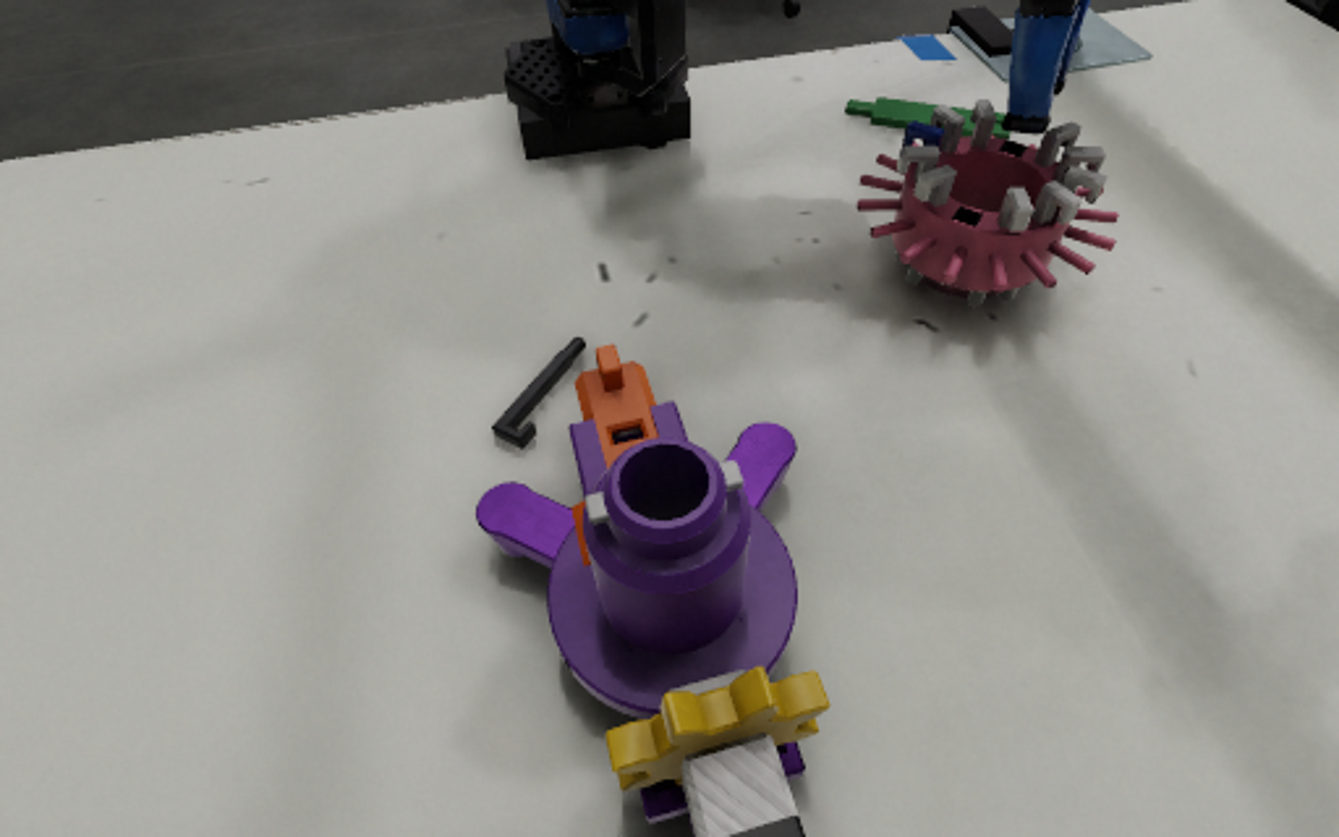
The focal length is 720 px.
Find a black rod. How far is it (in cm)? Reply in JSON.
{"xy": [524, 406], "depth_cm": 30.3}
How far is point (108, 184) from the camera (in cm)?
42.8
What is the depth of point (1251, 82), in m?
0.45
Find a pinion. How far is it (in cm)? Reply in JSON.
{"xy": [780, 715], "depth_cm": 18.1}
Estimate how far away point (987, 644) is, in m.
0.24
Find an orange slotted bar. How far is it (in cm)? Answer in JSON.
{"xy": [600, 401], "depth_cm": 27.8}
